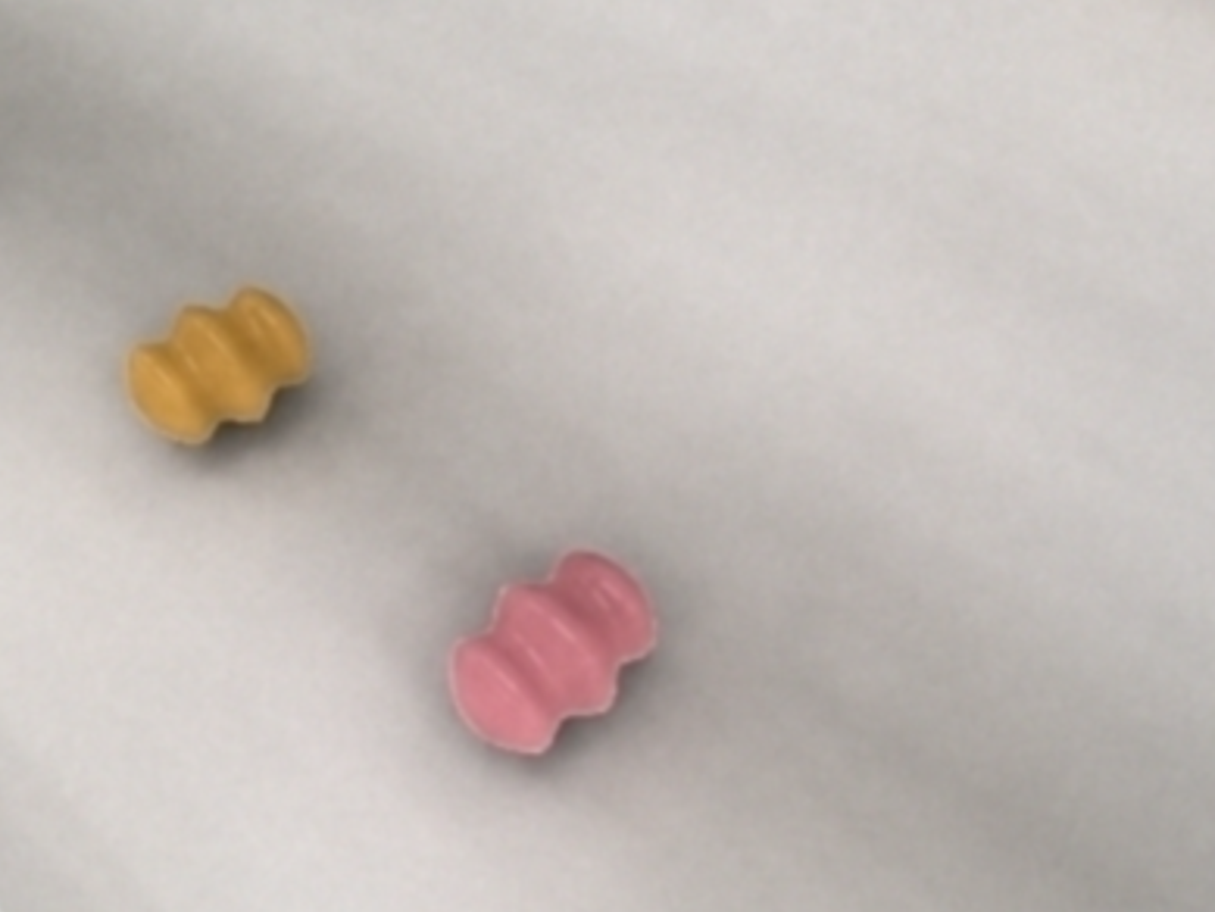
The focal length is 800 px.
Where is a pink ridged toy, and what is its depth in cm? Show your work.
Pixel: (566, 623)
Opposite edges: (474, 729), (630, 573)
Size in the image = sqrt((630 - 474)^2 + (729 - 573)^2) = 221 px
Actual size: about 3.6 cm
Depth = focal length * actual size / size in the image = 800 * 3.6 / 221 = 13.0 cm
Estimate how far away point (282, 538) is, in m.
0.16
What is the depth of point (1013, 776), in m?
0.14
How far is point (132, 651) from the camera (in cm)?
15.1
